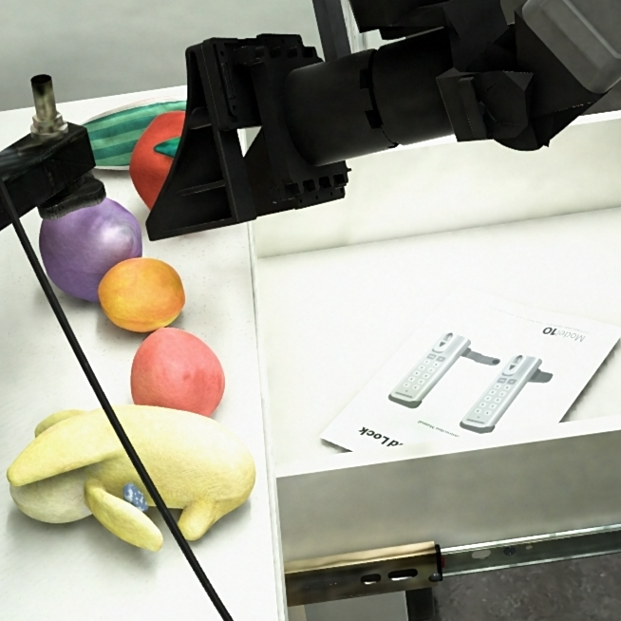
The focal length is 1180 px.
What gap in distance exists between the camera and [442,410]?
0.893 metres

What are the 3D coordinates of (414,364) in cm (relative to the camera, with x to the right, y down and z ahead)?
(8.2, 4.2, 93.7)

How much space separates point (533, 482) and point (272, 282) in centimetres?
37.5

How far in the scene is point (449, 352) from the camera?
945 mm

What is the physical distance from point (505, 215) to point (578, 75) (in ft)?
1.771

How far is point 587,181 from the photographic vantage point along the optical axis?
1.071m

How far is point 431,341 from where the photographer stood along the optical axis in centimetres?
95.7

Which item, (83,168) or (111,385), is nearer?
(83,168)

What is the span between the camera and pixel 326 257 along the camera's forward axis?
42.42 inches

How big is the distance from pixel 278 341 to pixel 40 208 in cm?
40.1

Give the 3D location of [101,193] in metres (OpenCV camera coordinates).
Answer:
(-0.110, -0.061, 0.619)

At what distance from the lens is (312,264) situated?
3.515 ft

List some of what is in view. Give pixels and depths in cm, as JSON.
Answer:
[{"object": "small orange toy fruit", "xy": [132, 283], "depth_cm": 72.5}, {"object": "drawer runner", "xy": [414, 575], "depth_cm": 77.9}]

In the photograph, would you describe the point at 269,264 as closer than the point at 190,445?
No

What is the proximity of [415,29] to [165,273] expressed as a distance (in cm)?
22.5

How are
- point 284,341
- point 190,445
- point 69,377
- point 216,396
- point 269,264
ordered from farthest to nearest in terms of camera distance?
1. point 269,264
2. point 284,341
3. point 69,377
4. point 216,396
5. point 190,445

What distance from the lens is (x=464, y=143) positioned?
1036 millimetres

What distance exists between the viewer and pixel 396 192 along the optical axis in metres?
1.059
